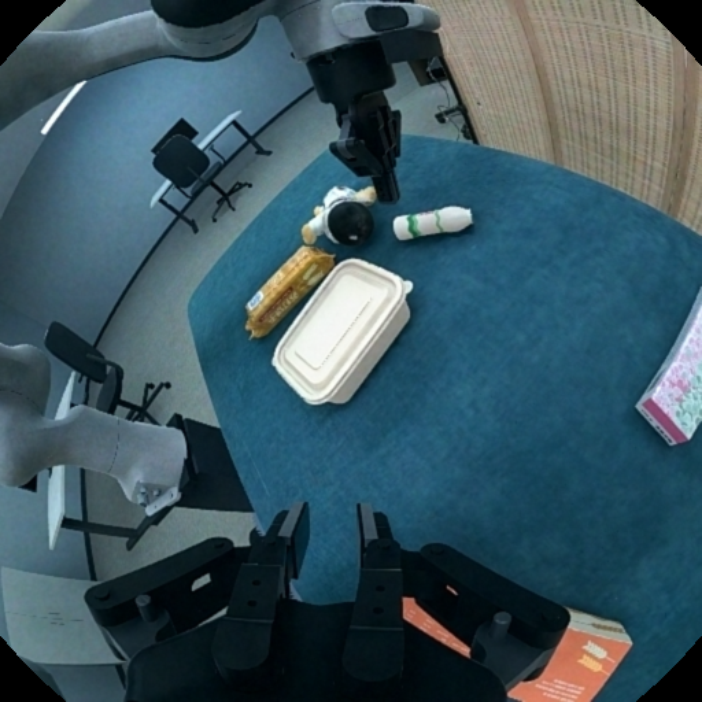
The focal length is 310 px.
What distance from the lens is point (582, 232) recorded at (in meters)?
0.307

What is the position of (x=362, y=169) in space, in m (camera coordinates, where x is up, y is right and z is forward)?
(0.174, 0.011, 0.264)

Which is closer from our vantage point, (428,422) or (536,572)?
(536,572)

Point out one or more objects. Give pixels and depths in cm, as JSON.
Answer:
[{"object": "gold biscuit packet", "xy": [276, 291], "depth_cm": 49.1}, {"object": "beige rectangular container lid", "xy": [335, 321], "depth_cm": 37.8}]

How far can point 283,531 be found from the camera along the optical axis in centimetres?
10.6

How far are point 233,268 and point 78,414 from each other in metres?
0.501

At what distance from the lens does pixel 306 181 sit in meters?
0.728

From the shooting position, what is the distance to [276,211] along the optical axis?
73.7 centimetres

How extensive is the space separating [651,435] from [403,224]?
1.356ft

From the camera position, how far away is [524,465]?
258 millimetres

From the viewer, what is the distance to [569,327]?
0.282 m

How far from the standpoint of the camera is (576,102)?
55.4cm

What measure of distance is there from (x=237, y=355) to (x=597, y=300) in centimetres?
57.5

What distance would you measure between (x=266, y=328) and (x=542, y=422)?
0.441m

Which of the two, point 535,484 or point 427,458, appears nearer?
point 535,484

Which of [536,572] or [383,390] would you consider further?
[383,390]

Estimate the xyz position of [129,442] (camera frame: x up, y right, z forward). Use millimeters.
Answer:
(-160, -387, 433)

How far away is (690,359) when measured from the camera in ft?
0.529
